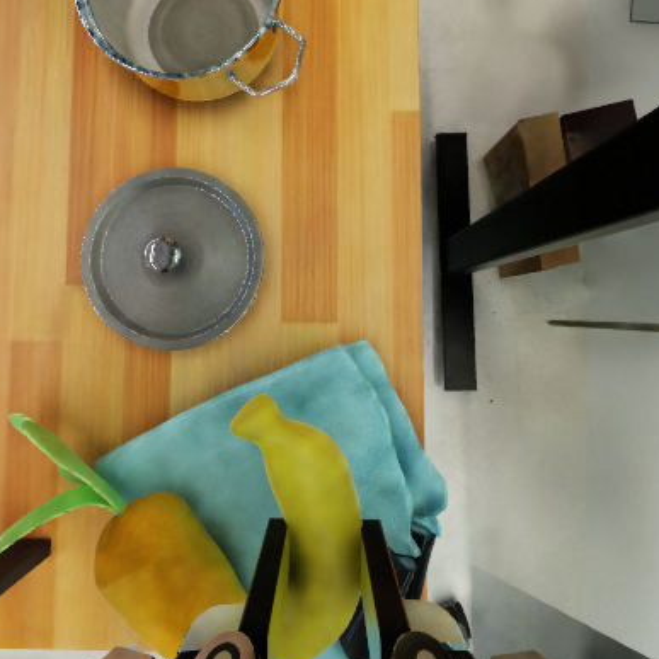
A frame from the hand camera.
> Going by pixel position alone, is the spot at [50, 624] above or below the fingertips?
below
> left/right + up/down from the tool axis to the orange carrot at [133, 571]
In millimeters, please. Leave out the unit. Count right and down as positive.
[-72, 16]
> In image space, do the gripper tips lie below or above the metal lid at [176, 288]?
below
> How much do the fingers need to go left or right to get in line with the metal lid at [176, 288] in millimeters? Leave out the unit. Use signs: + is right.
-79
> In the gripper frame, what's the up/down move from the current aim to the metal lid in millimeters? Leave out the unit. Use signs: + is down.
-94
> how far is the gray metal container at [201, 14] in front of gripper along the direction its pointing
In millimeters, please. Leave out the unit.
57
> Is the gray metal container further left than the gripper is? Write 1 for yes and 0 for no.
1
